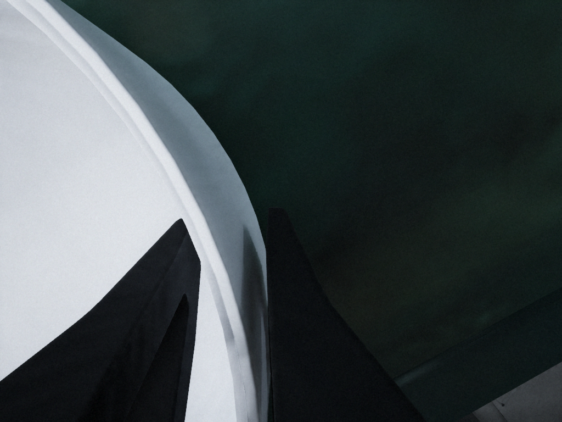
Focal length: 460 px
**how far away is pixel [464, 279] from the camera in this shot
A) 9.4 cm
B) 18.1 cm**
B)

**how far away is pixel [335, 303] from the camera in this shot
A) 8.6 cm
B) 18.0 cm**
B)

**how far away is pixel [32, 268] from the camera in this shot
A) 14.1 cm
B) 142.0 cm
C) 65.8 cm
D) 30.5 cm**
A)

